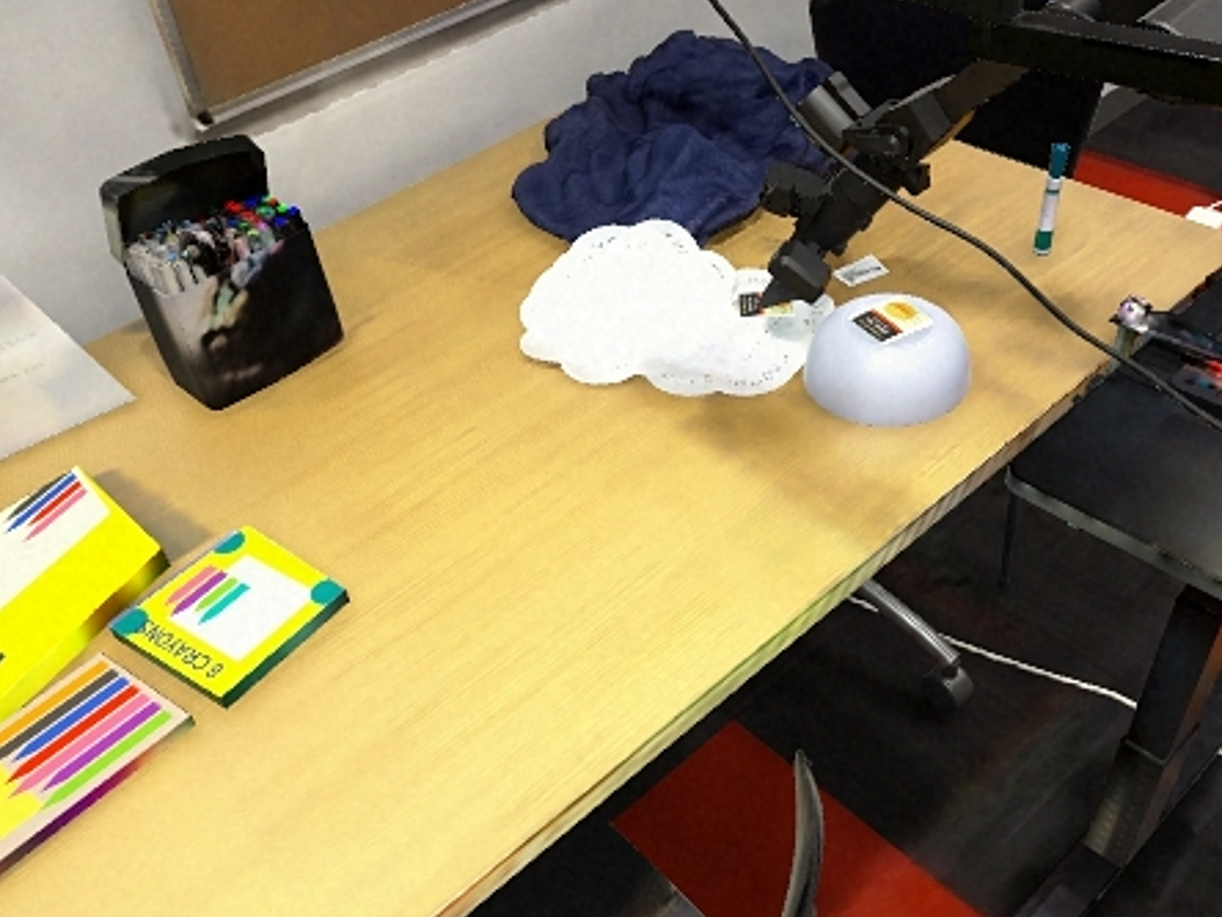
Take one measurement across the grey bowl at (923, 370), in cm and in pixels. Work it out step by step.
Actual size ≈ 16.5 cm
Edges: (803, 360), (971, 360)
Size in the image = 971 − 803 = 168 px
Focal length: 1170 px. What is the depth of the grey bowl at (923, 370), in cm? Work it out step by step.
Distance from the camera = focal length × actual size ÷ size in the image = 1170 × 16.5 ÷ 168 = 114.9 cm
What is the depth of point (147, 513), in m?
1.191
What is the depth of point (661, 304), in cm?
135.8
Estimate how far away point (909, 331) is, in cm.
116.1
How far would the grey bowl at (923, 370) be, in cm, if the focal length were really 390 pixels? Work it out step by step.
Distance from the camera = focal length × actual size ÷ size in the image = 390 × 16.5 ÷ 168 = 38.3 cm
